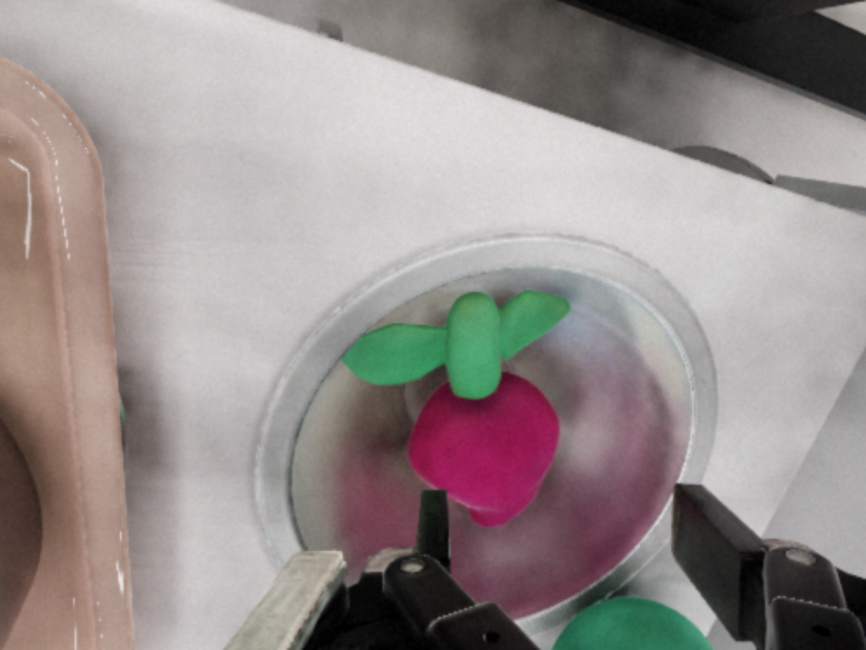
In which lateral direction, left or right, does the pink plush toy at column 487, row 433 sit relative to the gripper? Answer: left
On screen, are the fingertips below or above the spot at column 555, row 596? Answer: above
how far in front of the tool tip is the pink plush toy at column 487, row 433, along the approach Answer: around 4.9 centimetres
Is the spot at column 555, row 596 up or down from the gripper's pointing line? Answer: down
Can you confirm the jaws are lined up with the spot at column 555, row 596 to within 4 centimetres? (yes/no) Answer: no
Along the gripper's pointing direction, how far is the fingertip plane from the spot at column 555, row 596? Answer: around 5.8 centimetres
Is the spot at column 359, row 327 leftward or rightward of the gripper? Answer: left
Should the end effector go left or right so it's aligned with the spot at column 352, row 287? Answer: left
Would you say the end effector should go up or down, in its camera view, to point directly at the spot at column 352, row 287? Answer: up
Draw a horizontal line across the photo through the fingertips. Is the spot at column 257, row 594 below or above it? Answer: below
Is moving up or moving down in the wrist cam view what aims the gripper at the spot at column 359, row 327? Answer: up
